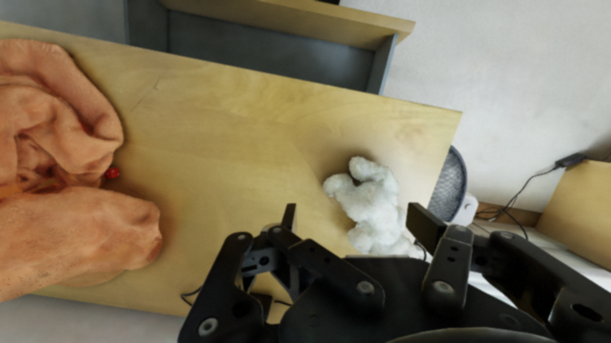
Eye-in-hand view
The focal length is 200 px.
How much distance separates the camera from the spot at (523,34)? Roughly is fine. Answer in a sentence.

Judging by eye, the spot at (523,34) is 37 in from the camera.

Hey, which is nearer the camera, the power brick located at (577,155) or the white fluffy toy located at (379,190)? Answer in a sentence.

When the power brick located at (577,155) and the white fluffy toy located at (379,190) are compared by distance to the camera, the closer is the white fluffy toy.

Say which is more distant from the camera: the spot at (562,313) or the spot at (49,253). Answer in a sentence.

Between the spot at (562,313) and the spot at (49,253), the greater distance from the camera belongs to the spot at (49,253).

Of the spot at (90,107) and the spot at (483,10), which is a longer way from the camera? Answer in a sentence.

From the camera's viewpoint, the farther of the spot at (90,107) and the spot at (483,10) is the spot at (483,10).

How much distance separates the camera from the spot at (384,141)? Roughly is fine. Answer in a sentence.

The spot at (384,141) appears at a camera distance of 12 in.

Can you tell how far the spot at (73,152) is from the camera? Roughly is fine. Answer in a sentence.

The photo places the spot at (73,152) at a depth of 11 in.

